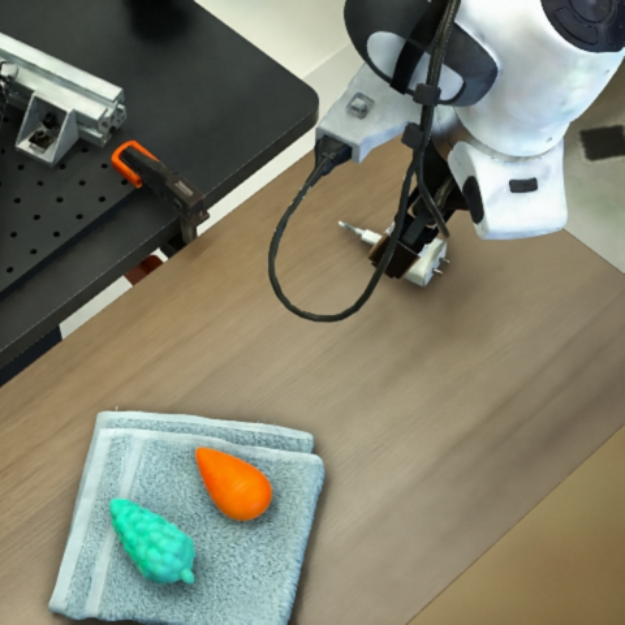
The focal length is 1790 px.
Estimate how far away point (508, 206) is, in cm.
123.8
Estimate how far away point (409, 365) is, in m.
1.413
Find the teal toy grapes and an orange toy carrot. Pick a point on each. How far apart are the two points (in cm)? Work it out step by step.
Teal toy grapes: pixel (160, 563), depth ≈ 126.9 cm
Orange toy carrot: pixel (237, 503), depth ≈ 130.5 cm
Difference in the image plane ≈ 6.7 cm
Depth difference = 130.5 - 126.9 = 3.6 cm
Straight-line distance = sqrt(difference in the image plane^2 + depth difference^2) = sqrt(6.7^2 + 3.6^2) = 7.6 cm
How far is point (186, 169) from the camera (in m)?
1.527
